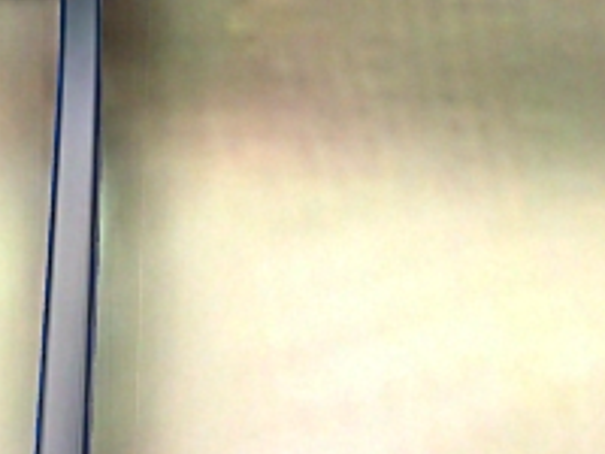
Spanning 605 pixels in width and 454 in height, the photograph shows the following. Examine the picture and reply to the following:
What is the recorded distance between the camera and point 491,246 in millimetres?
188

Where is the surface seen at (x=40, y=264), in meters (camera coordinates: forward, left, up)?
(0.180, 0.031, -0.005)

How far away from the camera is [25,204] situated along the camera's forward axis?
18.2cm

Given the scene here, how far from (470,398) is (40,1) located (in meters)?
0.072

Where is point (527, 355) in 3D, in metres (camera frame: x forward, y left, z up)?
(0.185, -0.027, -0.015)

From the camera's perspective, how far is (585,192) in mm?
192

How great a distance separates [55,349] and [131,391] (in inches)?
1.05

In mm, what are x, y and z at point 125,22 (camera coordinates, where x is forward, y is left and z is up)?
(191, 22, 26)

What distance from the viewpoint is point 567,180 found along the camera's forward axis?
19.2 cm

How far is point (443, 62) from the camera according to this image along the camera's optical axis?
0.195 m

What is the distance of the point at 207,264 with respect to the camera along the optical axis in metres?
0.183

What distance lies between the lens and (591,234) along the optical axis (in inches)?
7.49

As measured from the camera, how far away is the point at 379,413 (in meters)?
0.180

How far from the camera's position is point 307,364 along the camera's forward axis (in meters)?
0.181
